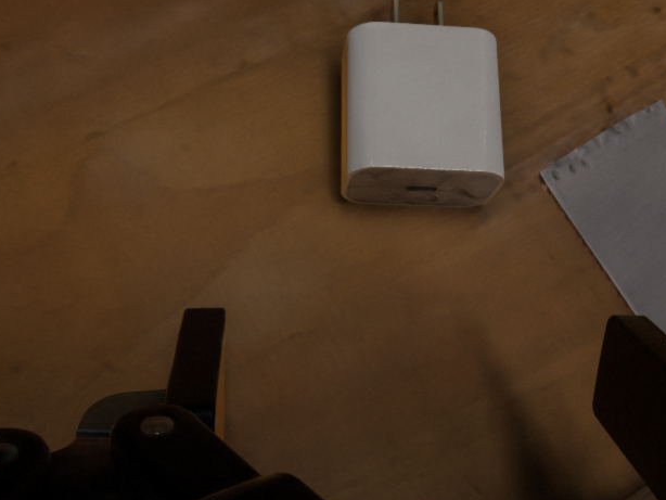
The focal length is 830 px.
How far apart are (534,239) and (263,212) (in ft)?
0.252

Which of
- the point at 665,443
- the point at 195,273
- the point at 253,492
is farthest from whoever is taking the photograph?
the point at 195,273

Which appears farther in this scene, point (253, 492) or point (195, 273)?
point (195, 273)

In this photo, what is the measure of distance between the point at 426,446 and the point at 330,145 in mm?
87

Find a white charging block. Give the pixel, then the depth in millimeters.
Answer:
[404,100], 213 millimeters

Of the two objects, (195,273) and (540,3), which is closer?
(195,273)

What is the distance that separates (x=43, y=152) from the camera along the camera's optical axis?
0.228 meters

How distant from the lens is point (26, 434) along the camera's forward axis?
4.08 inches

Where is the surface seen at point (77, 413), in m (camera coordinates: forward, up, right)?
(0.209, -0.041, -0.064)

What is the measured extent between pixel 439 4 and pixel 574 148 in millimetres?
58

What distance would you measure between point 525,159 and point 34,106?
14.1cm

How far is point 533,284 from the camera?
232 millimetres

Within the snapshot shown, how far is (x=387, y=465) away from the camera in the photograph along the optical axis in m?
0.213

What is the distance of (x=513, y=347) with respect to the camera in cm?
22.6

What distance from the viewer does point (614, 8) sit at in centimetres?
26.1

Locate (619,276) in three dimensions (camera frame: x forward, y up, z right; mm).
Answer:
(233, -7, 80)

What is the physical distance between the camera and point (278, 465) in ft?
0.690

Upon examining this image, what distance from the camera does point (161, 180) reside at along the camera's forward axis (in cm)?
22.9
